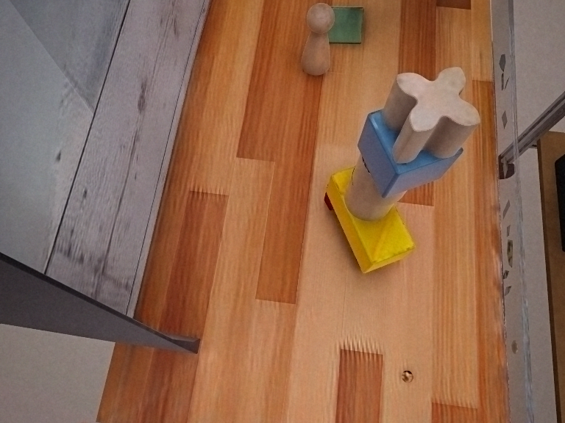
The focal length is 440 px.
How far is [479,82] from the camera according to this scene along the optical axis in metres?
0.363

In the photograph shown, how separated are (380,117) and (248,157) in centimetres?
17.1

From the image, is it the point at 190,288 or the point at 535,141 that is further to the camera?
the point at 535,141

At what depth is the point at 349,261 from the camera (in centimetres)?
31.2

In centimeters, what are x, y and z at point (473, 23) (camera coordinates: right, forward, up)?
(16.6, 38.4, 16.3)

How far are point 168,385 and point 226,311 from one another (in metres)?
0.059

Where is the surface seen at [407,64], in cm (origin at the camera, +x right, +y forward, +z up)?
(10.5, 36.9, 12.3)

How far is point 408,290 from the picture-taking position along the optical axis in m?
0.306

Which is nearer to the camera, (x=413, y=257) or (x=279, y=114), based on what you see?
(x=413, y=257)

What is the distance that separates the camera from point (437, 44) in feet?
1.235

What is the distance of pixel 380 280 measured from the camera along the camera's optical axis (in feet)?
1.009

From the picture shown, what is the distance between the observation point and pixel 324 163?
33.8 centimetres

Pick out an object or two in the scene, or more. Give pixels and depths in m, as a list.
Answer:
- wooden plus-shaped block [448,118]: 0.153 m
- plain wooden toy [315,65]: 0.355 m
- yellow block [380,242]: 0.256 m
- blue block [388,172]: 0.181 m
- plain wooden cylinder [366,212]: 0.247 m

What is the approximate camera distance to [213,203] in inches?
12.86

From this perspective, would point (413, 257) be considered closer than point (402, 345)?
No

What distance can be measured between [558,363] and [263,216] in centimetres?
56.1

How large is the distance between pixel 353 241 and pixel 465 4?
263 mm

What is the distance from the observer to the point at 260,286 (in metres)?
0.306
